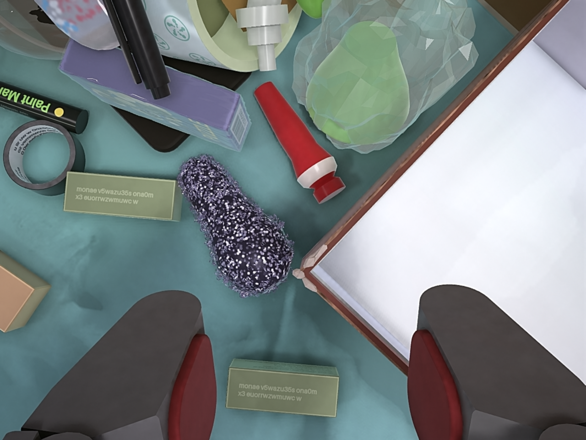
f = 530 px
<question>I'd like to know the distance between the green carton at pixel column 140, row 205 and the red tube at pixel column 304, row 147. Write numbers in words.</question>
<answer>Ninety-one millimetres.</answer>
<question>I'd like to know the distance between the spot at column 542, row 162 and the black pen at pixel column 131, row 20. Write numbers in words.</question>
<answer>Two hundred twenty-four millimetres.</answer>
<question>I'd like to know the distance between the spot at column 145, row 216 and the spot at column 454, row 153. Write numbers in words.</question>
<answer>One hundred seventy-one millimetres.</answer>
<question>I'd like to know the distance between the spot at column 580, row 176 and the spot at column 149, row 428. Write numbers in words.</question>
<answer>Two hundred seventy-two millimetres.</answer>
